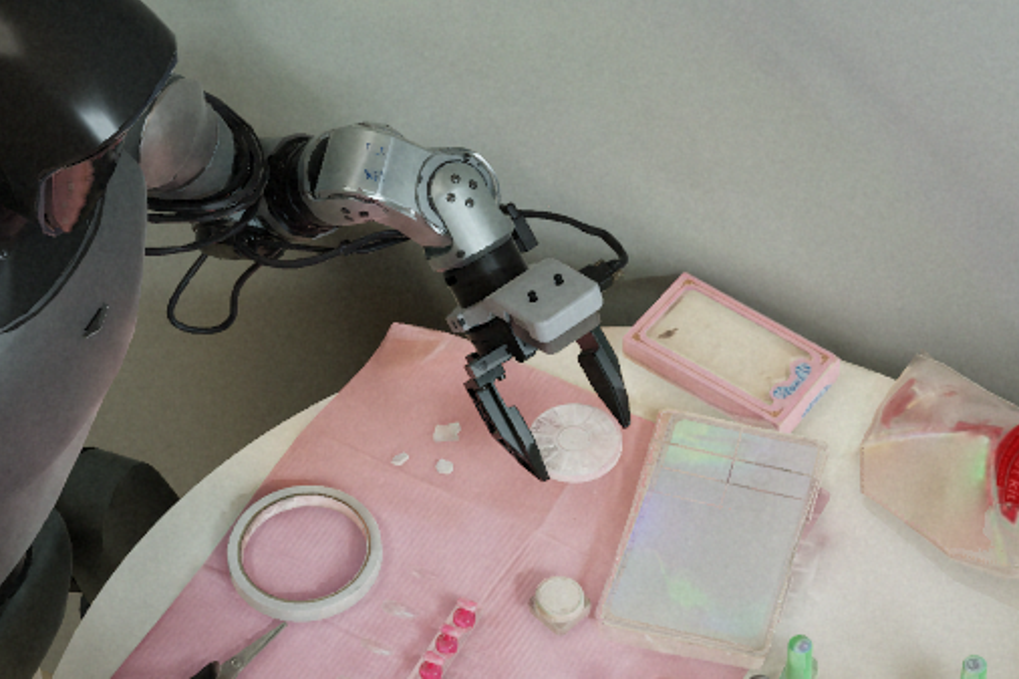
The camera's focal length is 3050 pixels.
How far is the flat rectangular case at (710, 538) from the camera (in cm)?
193.3
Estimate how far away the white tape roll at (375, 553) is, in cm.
190.1
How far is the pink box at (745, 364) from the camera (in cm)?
203.3
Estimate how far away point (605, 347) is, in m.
1.894
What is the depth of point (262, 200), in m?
1.898
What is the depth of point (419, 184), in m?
1.840
